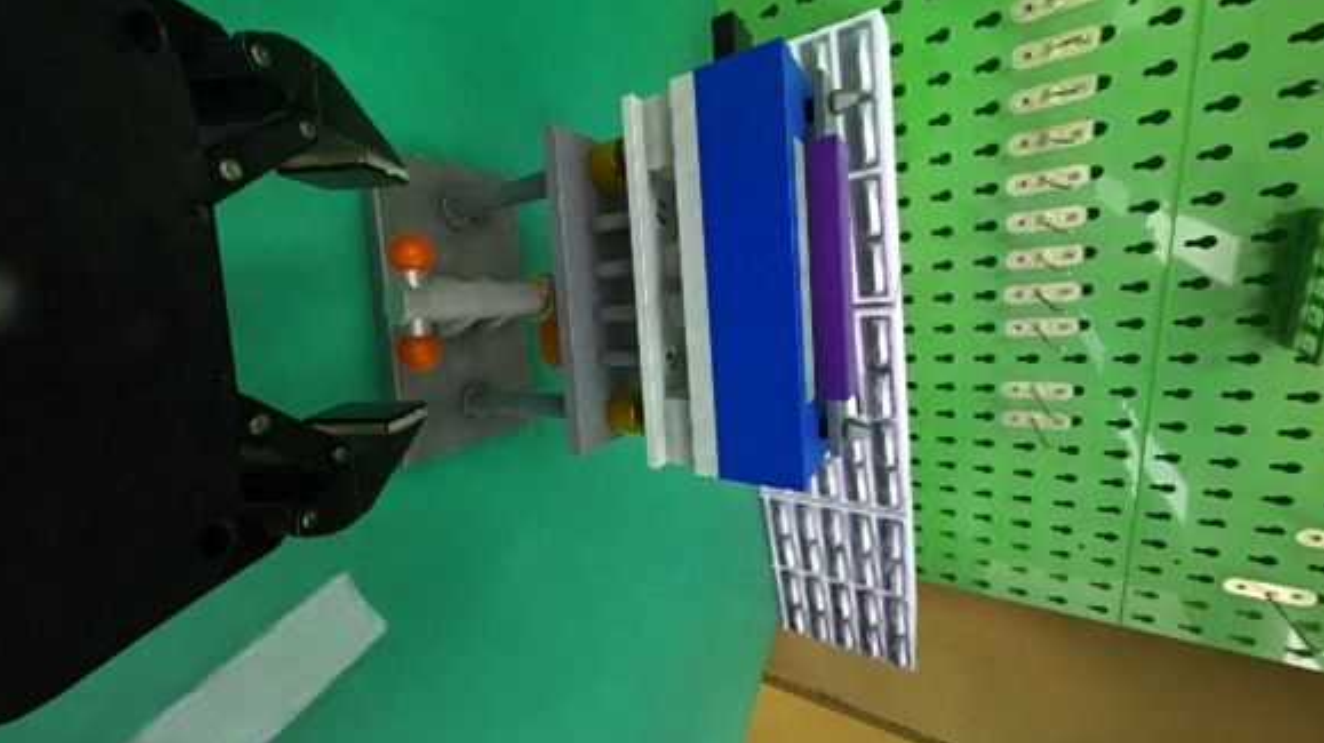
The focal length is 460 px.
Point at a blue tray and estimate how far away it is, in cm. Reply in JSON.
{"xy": [769, 314], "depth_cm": 15.6}
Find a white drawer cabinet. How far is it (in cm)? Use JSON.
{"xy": [867, 568], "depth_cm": 75.1}
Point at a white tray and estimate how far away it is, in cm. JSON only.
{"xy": [671, 433], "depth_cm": 19.1}
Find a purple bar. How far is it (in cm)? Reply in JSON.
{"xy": [838, 270], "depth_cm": 16.2}
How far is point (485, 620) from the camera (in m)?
0.320
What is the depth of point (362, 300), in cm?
25.6
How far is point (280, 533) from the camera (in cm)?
9.6
